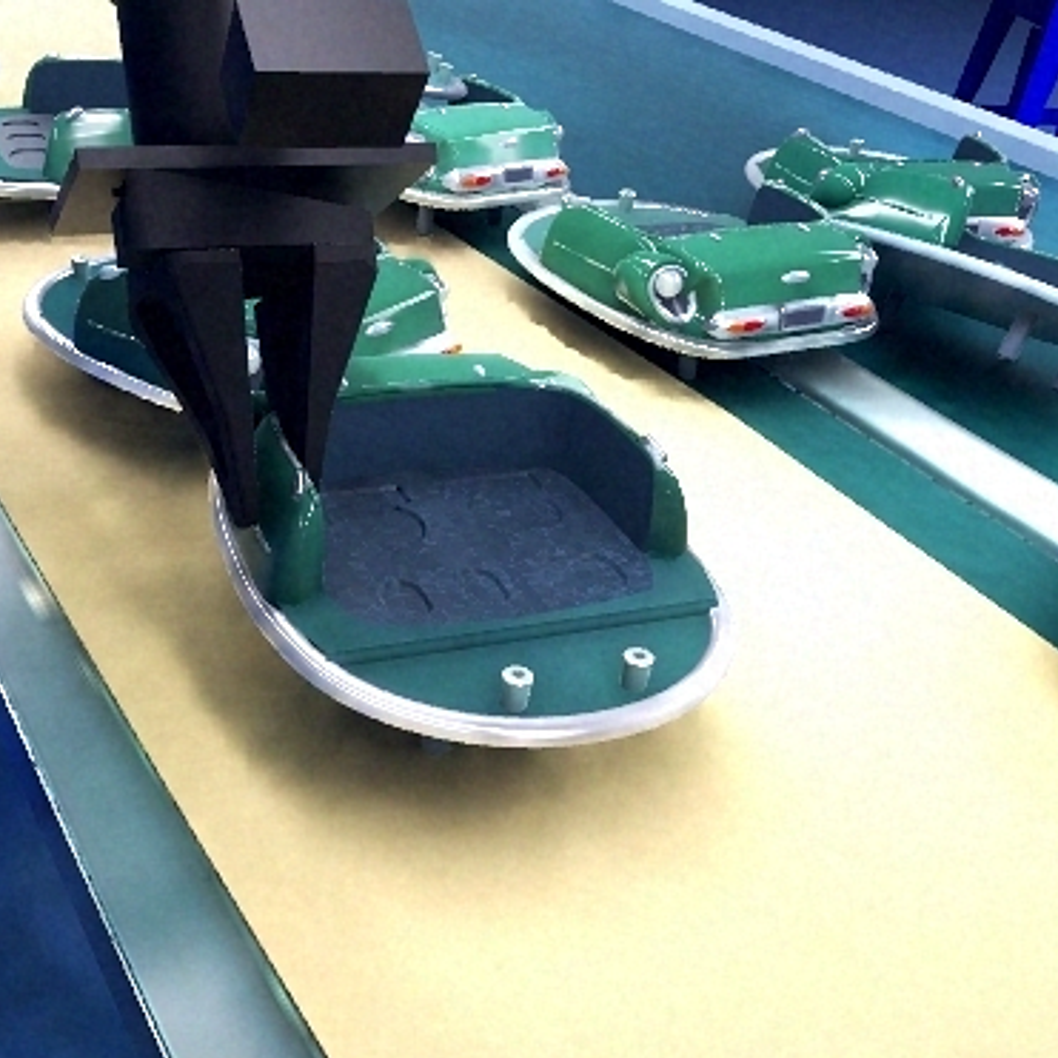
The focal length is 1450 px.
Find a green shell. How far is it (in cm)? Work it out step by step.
Position in the image: (440, 597)
Edges: (225, 567), (686, 536)
Span in pixels = √((686 − 225)² + (567 − 536)²) = 462 px
Actual span ≈ 14.3 cm
Distance = focal length × actual span / span in pixels = 1450 × 14.3 / 462 = 44.9 cm
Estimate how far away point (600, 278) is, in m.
0.67
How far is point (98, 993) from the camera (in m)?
1.29
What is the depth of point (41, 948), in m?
1.33
